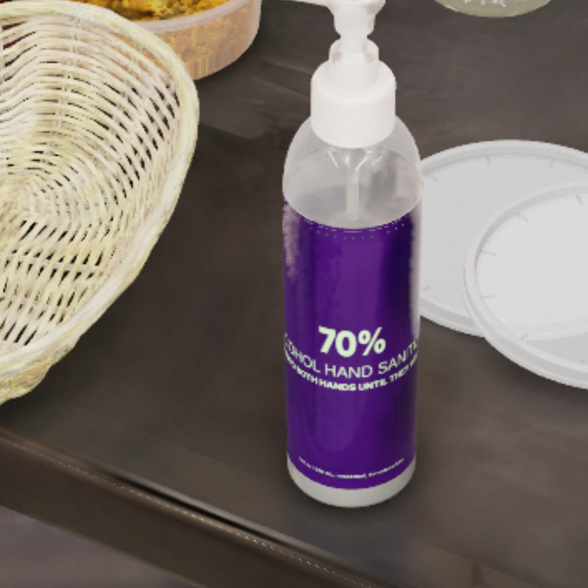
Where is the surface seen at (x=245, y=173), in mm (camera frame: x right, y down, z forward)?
(-20, -50, 1108)

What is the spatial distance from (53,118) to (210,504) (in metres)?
0.218

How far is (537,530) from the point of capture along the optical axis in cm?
94.7

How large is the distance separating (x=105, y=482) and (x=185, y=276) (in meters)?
0.121

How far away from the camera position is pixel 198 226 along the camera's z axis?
1.081 m

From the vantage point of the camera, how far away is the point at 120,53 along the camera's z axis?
3.568ft

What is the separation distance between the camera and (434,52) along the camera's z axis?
1.173m

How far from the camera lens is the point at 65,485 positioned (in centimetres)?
97.9

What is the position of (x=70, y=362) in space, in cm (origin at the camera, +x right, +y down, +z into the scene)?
(-8.5, 2.6, 101.9)

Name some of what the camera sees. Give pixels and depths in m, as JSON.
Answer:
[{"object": "purple pump bottle", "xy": [364, 462], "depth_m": 0.939}]

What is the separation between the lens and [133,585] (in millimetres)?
1312

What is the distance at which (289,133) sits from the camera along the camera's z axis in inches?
44.43

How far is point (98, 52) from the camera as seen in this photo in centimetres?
109.4
